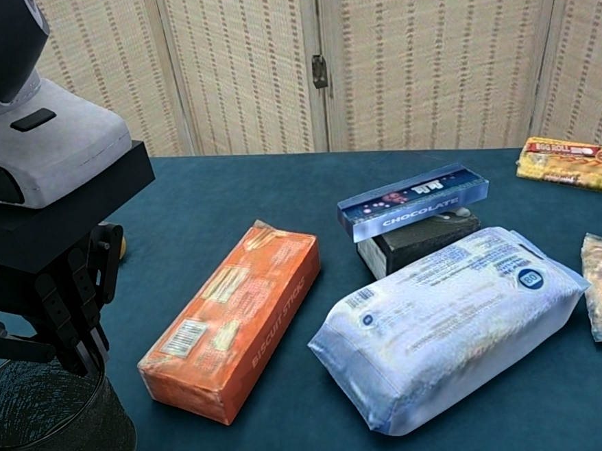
How far from the camera would you say the orange box seen at x=228, y=354 is in inches? Answer: Somewhere near 17.6 in.
Of the spot at pixel x=360, y=61 and the dark blue box seen at x=359, y=217, which has the smaller depth? Answer: The dark blue box seen at x=359, y=217 is closer to the camera.
Please determine how far apart the dark blue box seen at x=359, y=217 and the orange box seen at x=228, y=354 are. (Unit: inches) Answer: Around 7.4 in.
